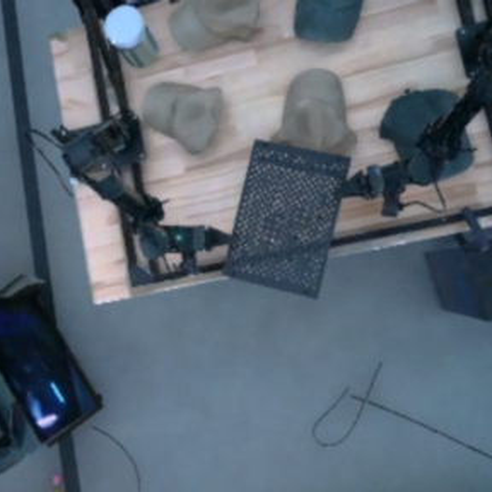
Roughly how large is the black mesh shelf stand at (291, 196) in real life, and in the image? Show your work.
True size ≈ 31.8 cm
Endpoints: (269, 286), (303, 148)
Apparent size = √((303 − 269)² + (286 − 148)²) = 142 px
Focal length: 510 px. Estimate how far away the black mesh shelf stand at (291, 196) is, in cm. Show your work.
Depth = focal length × true size / apparent size = 510 × 31.8 / 142 = 114.2 cm
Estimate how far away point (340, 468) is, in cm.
199.8
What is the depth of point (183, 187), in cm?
133.9
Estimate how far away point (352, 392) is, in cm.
200.5
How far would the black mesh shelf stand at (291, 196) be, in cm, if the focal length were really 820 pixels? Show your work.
Depth = focal length × true size / apparent size = 820 × 31.8 / 142 = 183.6 cm
